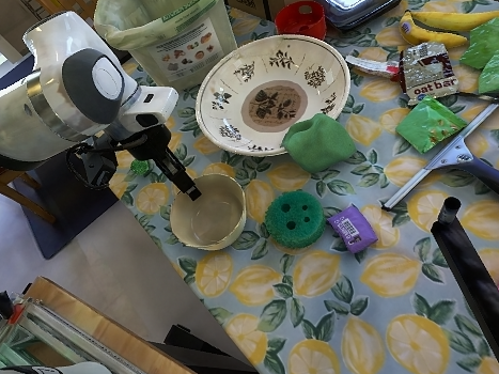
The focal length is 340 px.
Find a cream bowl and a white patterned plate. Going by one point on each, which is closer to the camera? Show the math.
Cream bowl: pixel (222, 196), depth ≈ 68.3 cm
White patterned plate: pixel (285, 76), depth ≈ 80.8 cm
Depths: 68.3 < 80.8
Closer: cream bowl
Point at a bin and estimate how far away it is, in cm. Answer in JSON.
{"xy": [140, 2], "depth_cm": 82.8}
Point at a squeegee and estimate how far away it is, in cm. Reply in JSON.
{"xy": [493, 177], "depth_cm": 54.2}
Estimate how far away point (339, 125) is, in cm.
63.6
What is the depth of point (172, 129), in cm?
83.6
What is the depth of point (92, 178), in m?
0.485
